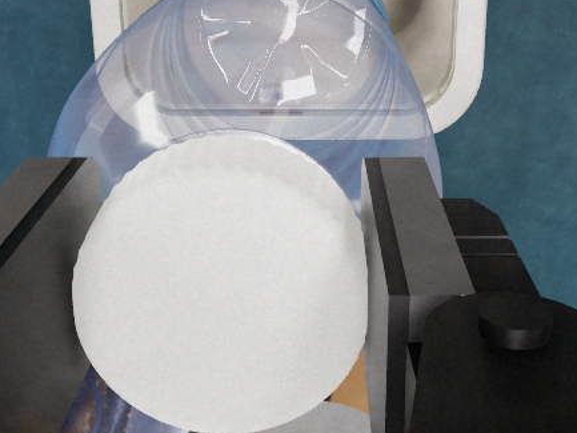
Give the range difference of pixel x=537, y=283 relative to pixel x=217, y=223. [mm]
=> 452
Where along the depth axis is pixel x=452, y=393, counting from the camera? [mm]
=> 55
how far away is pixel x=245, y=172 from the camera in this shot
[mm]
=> 90
